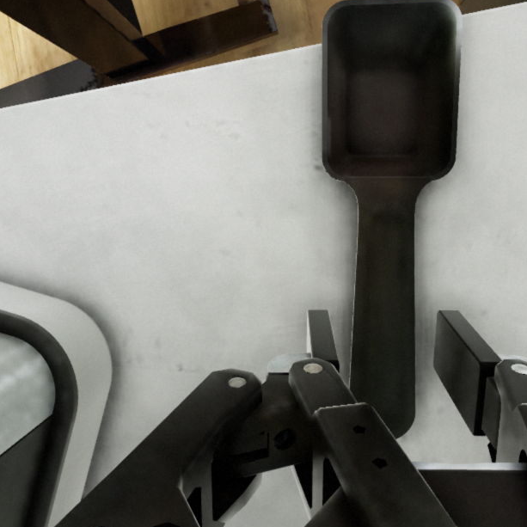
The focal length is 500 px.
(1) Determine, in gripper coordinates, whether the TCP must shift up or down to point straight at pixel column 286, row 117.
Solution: In the gripper frame, the vertical direction toward pixel column 286, row 117 is up.
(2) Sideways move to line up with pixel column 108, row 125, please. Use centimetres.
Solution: Close to 10.1 centimetres left.
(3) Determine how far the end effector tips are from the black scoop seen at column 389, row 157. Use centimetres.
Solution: About 6.3 centimetres from the black scoop seen at column 389, row 157.
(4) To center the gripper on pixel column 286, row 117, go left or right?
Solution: Left.
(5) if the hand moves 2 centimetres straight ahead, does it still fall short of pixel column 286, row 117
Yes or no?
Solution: yes
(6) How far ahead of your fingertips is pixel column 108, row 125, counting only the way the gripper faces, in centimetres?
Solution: That'd be 3.9 centimetres.
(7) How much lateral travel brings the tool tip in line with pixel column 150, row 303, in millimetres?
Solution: Roughly 84 millimetres left.
